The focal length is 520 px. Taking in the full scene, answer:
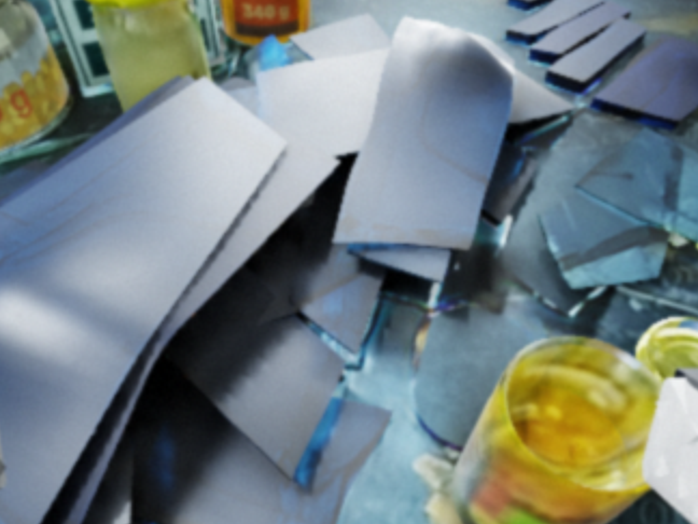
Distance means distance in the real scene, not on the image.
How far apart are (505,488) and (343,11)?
540 millimetres

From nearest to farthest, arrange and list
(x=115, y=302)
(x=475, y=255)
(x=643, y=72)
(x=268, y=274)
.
1. (x=115, y=302)
2. (x=268, y=274)
3. (x=475, y=255)
4. (x=643, y=72)

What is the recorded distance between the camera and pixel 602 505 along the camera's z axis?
6.65 inches

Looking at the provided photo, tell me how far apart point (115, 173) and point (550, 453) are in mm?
225

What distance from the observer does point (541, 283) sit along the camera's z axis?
0.346 metres

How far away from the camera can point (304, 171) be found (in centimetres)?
29.0

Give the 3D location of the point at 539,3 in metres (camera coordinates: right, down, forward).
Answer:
(0.195, -0.265, 0.614)

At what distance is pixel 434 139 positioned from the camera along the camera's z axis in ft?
1.089

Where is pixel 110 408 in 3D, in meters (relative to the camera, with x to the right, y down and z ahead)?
(-0.090, 0.055, 0.182)

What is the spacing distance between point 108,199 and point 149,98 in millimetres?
105

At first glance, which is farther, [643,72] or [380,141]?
[643,72]

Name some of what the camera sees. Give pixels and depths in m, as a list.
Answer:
- open yellow jar [520,466]: 0.176 m
- grey strip [569,7]: 0.593 m

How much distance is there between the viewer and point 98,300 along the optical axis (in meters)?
0.188

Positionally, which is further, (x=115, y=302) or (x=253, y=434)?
(x=253, y=434)

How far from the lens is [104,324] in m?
0.184

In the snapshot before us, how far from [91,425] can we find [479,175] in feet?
0.820

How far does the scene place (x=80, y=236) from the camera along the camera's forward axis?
210 mm

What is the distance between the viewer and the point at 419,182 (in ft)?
1.025
